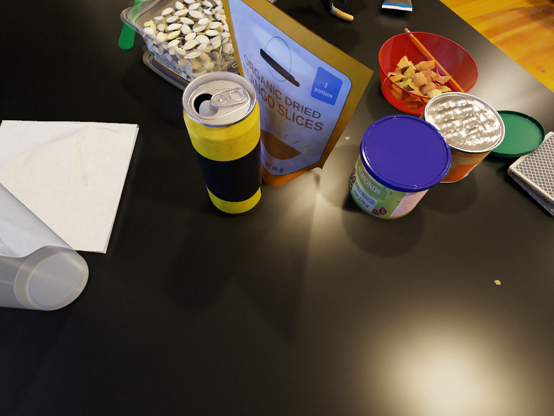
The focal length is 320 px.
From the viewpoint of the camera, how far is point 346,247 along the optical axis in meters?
0.330

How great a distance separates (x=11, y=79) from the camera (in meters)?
0.427

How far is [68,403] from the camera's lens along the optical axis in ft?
0.857

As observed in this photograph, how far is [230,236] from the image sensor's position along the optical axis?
33.2 cm

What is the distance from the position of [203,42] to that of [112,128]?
0.499ft

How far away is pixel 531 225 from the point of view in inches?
13.69

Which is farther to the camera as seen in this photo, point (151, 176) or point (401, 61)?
point (401, 61)

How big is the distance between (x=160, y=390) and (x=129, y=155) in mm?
248

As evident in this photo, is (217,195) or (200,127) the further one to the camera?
(217,195)

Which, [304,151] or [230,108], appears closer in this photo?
[230,108]

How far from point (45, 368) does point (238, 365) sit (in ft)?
0.544

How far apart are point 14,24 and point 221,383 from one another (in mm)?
593

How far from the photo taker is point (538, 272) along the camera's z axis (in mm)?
323

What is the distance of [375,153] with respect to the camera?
30.5 cm

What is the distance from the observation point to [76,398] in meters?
0.263

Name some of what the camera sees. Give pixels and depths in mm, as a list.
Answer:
- soda can (230, 177): 268 mm
- silver topped can (466, 162): 331 mm

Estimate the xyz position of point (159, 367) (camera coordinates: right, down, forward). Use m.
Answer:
(-0.102, 0.139, 0.275)

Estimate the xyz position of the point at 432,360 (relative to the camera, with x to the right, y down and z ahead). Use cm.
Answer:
(14.0, 13.7, 28.3)
